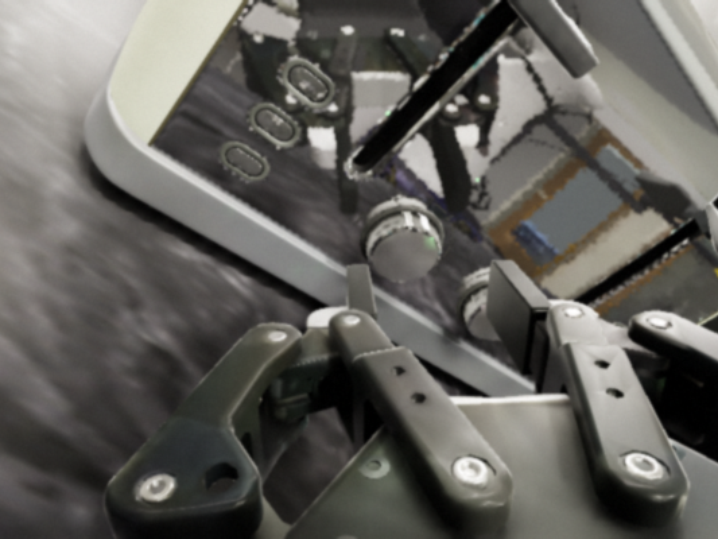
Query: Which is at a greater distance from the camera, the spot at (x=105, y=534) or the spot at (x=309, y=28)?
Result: The spot at (x=309, y=28).
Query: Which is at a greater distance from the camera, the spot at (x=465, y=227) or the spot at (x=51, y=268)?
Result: The spot at (x=465, y=227).
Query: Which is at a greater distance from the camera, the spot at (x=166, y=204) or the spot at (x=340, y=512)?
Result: The spot at (x=166, y=204).
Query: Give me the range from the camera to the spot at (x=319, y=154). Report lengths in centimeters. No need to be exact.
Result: 16 centimetres.
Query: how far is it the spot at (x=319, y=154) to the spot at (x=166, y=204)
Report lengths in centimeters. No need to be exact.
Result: 6 centimetres.
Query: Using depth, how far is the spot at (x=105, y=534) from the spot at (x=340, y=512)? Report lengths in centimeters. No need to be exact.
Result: 7 centimetres.
